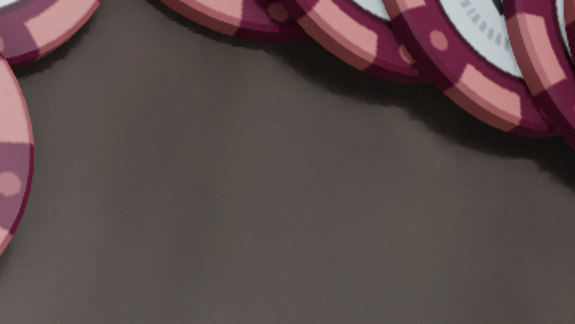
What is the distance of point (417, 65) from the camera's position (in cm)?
22.9

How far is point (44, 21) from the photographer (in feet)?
0.696

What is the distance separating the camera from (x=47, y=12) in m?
0.213

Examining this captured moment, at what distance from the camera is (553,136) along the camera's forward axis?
237mm

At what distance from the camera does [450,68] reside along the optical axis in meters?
0.227

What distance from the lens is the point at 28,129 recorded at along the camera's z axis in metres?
0.201

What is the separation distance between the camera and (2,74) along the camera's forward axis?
7.96 inches

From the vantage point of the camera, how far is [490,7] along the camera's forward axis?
23.6 centimetres

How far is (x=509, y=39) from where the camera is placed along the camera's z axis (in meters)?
0.234
